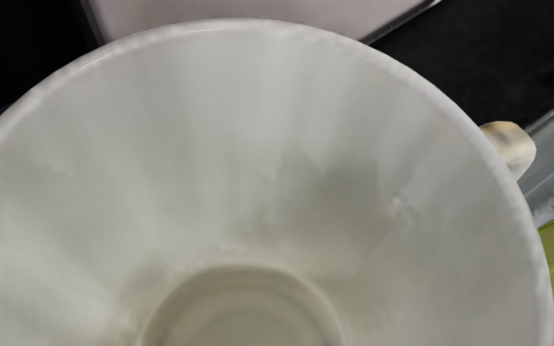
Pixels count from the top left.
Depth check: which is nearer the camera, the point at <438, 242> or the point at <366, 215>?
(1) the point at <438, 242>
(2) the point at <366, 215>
(1) the point at <438, 242>
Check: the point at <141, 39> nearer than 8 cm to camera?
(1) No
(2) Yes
(1) No
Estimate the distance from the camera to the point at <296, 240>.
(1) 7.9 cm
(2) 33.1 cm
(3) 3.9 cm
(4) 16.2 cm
(4) 16.2 cm
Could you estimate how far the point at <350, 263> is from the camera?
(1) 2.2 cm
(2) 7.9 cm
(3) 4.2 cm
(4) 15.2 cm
(4) 15.2 cm
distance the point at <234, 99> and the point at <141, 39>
2.4 cm.
